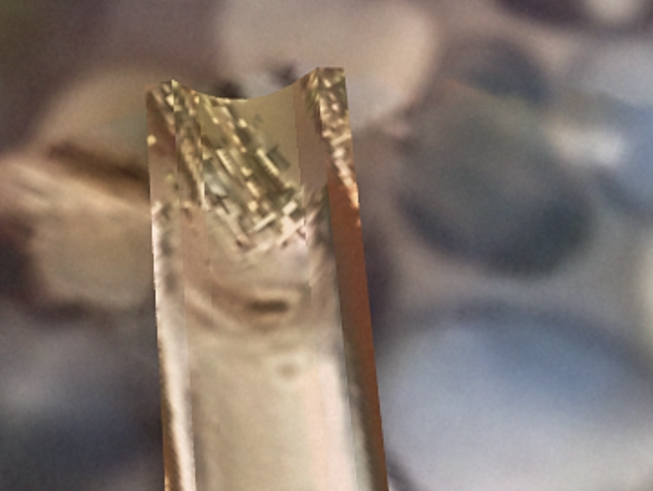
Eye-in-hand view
Question: For this image, determine the depth of the short pale bamboo offcut seen at [286, 308].
Answer: 18.6 cm

Question: For this image, determine the depth of the point at [228, 127].
Answer: 19.7 cm

Question: For this image, determine the depth of the point at [214, 395].
Answer: 17.6 cm

Question: For this image, determine the depth of the point at [228, 278].
Answer: 18.7 cm

